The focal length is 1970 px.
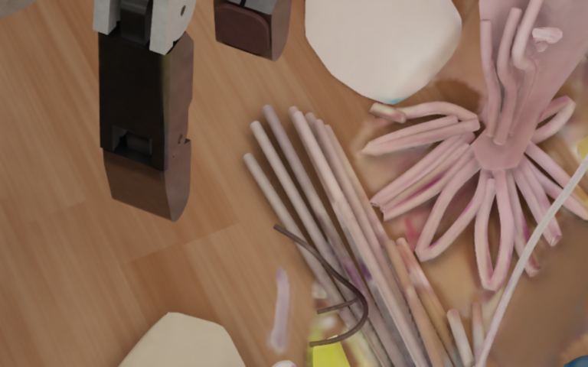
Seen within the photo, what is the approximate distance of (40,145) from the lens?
4.221 ft

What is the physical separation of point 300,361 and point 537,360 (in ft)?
0.464

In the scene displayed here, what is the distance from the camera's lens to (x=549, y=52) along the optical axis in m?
1.192

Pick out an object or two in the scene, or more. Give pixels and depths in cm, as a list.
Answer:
- short whitish rod (460, 331): 115.1 cm
- thin tan rod (413, 297): 117.2 cm
- pink pipe cleaner craft (533, 30): 114.5 cm

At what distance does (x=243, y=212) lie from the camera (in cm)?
124.6

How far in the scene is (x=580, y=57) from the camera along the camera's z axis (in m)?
1.210

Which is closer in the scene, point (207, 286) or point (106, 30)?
point (106, 30)

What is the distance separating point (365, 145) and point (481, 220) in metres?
0.100

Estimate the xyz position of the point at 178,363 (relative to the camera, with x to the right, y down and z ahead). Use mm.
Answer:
(-67, 105, 1141)

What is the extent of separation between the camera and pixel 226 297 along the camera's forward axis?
3.964ft

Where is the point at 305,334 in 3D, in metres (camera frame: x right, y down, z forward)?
(0.007, 0.091, 1.189)

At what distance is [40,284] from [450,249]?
0.255 metres

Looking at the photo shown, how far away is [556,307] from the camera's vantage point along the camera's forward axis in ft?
3.906

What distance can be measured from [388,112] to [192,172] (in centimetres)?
13.3

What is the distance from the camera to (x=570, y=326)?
1182 millimetres

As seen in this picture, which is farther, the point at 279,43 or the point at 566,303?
the point at 566,303

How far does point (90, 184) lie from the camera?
1.265 m

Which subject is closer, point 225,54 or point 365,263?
point 365,263
